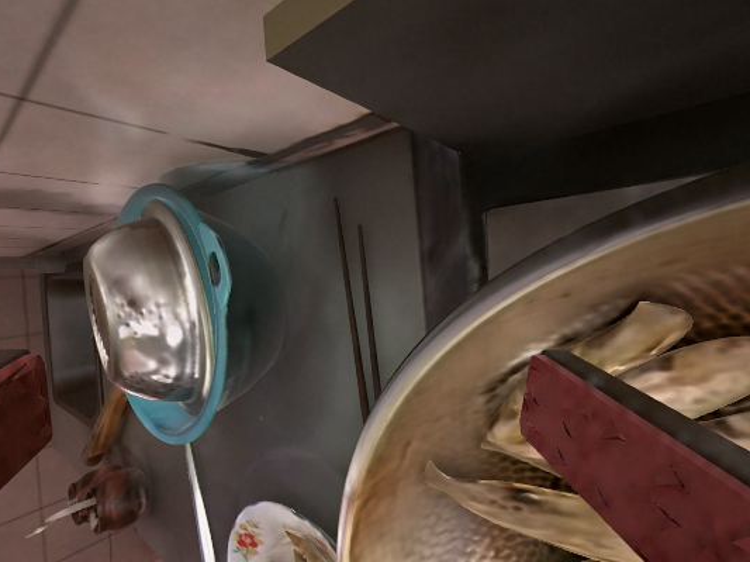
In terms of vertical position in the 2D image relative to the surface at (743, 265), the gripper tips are further down.
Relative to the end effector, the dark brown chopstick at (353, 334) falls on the right.
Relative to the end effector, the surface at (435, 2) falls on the right.
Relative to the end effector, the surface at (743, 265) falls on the right.
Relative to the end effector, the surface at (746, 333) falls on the right.
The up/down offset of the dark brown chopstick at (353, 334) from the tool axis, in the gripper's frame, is 7 cm down.
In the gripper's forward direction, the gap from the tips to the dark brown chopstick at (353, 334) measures 21 cm.
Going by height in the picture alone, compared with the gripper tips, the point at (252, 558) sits lower.
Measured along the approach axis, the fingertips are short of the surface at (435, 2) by 7 cm.
